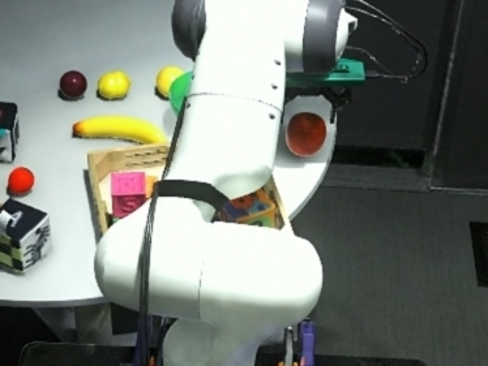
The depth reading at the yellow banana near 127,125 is 2.04 m.
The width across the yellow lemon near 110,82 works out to 0.06 m.
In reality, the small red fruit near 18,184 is 0.04 m wide.
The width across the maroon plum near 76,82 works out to 0.05 m.
